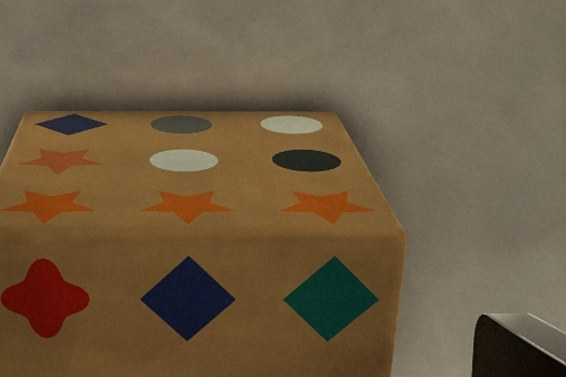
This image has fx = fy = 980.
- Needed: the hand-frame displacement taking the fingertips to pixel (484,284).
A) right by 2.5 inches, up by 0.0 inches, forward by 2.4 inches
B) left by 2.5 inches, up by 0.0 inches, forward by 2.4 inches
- A)
